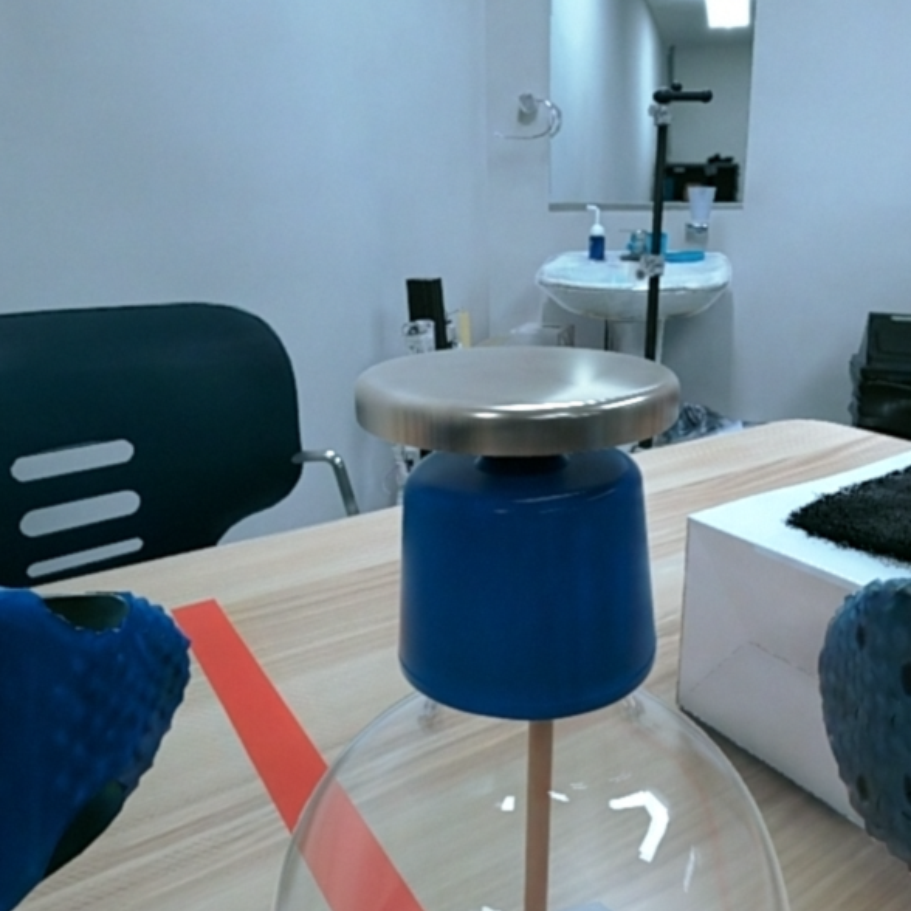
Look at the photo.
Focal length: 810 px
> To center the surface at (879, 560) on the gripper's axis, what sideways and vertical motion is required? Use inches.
right 4.2, down 0.9
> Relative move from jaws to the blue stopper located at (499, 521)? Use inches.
left 0.0, up 0.6, forward 0.2
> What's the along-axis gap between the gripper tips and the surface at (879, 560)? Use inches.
5.5
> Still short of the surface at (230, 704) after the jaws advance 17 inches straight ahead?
No.
